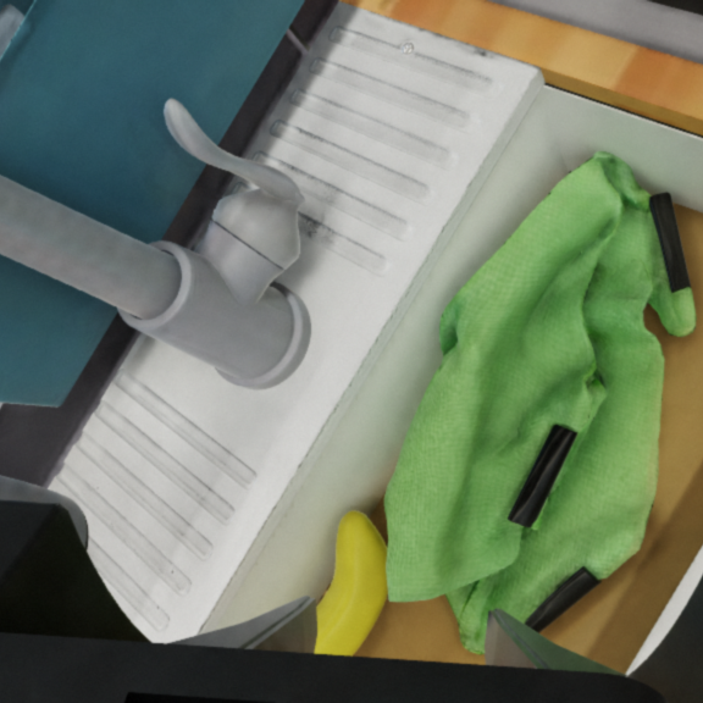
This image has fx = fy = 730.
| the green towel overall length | 24cm |
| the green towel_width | 11cm |
